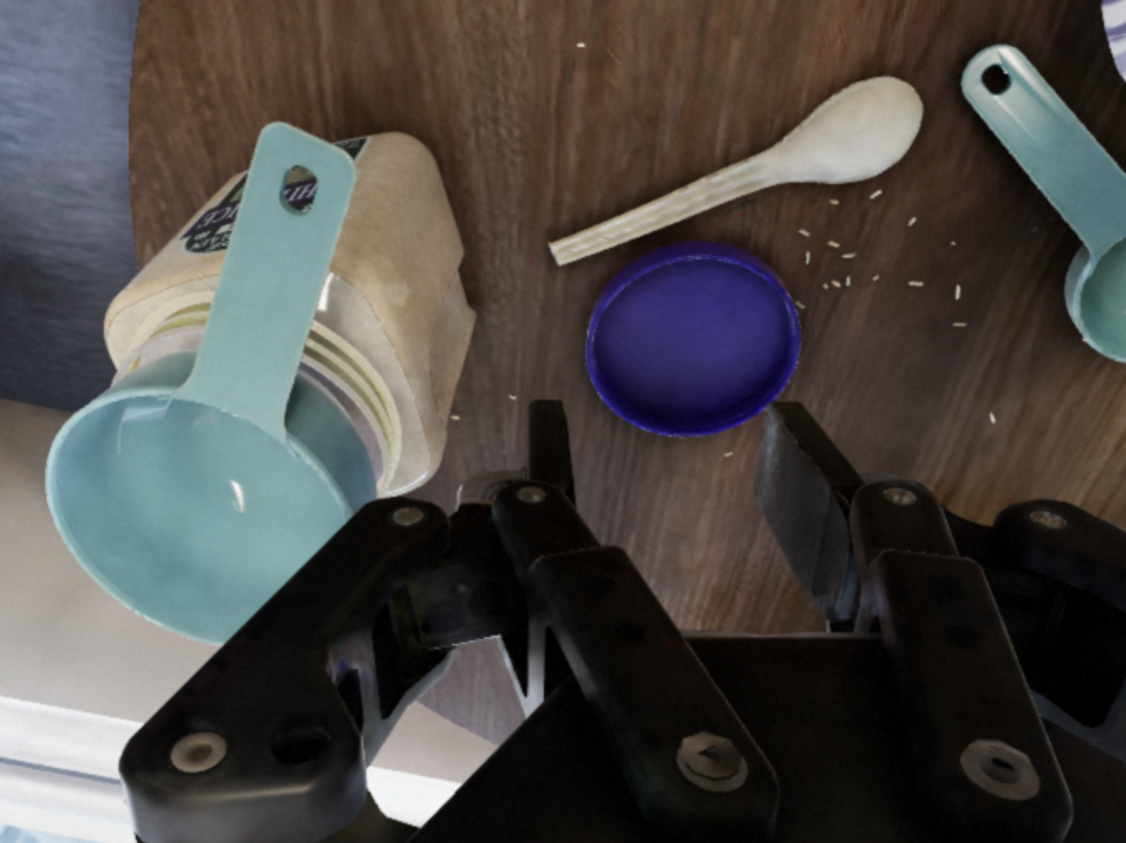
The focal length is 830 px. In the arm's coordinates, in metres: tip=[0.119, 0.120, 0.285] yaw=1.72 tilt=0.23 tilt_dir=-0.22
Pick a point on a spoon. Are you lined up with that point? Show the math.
Spoon: at (829, 148)
Spot straight below the gripper: (632, 129)
Error right in the picture ~ 0.074 m
Error up in the picture ~ -0.002 m
Picture right, in the arm's axes = (cos(yaw), sin(yaw)) = (cos(1.72), sin(1.72)) = (-0.149, 0.989)
Picture up, in the arm's axes = (-sin(yaw), cos(yaw)) = (-0.989, -0.149)
Move = error right * picture right + error up * picture up = 0.074 * (-0.149, 0.989) + (-0.002) * (-0.989, -0.149) = (-0.009, 0.073) m
Target = tip + move = (0.119, 0.120) + (-0.009, 0.073) = (0.110, 0.193) m
Length of the move = sqrt((-0.009)**2 + 0.073**2) = 0.074 m
Lined up (within 0.02 m)? 0.074 >= 0.02, so no
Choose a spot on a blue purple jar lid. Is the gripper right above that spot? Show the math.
Blue purple jar lid: at (661, 326)
Spot straight below the gripper: (632, 129)
Error right in the picture ~ 0.020 m
Error up in the picture ~ -0.086 m
Picture right, in the arm's axes = (cos(yaw), sin(yaw)) = (cos(1.72), sin(1.72)) = (-0.149, 0.989)
Picture up, in the arm's axes = (-sin(yaw), cos(yaw)) = (-0.989, -0.149)
Move = error right * picture right + error up * picture up = 0.020 * (-0.149, 0.989) + (-0.086) * (-0.989, -0.149) = (0.082, 0.033) m
Target = tip + move = (0.119, 0.120) + (0.082, 0.033) = (0.201, 0.153) m
Length of the move = sqrt(0.082**2 + 0.033**2) = 0.088 m
Lined up (within 0.02 m)? 0.088 >= 0.02, so no
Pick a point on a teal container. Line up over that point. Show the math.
Teal container: at (159, 527)
Spot straight below the gripper: (632, 129)
Error right in the picture ~ -0.151 m
Error up in the picture ~ -0.081 m
Picture right, in the arm's axes = (cos(yaw), sin(yaw)) = (cos(1.72), sin(1.72)) = (-0.149, 0.989)
Picture up, in the arm's axes = (-sin(yaw), cos(yaw)) = (-0.989, -0.149)
Move = error right * picture right + error up * picture up = -0.151 * (-0.149, 0.989) + (-0.081) * (-0.989, -0.149) = (0.103, -0.137) m
Target = tip + move = (0.119, 0.120) + (0.103, -0.137) = (0.222, -0.017) m
Length of the move = sqrt(0.103**2 + (-0.137)**2) = 0.171 m
Lined up already (within 0.02 m)? 0.171 >= 0.02, so no
